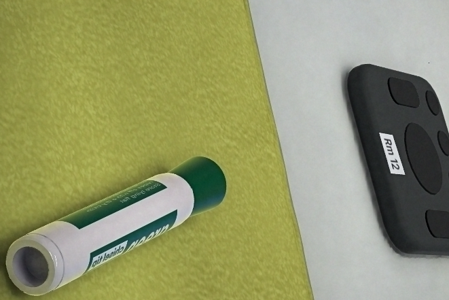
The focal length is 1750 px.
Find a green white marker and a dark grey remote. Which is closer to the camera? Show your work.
Green white marker: pixel (51, 257), depth ~ 51.1 cm
Dark grey remote: pixel (414, 139), depth ~ 79.7 cm
Comparison: 51.1 < 79.7
Closer to the camera: green white marker
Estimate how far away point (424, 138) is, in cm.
80.7
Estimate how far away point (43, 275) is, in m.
0.521
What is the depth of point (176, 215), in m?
0.580
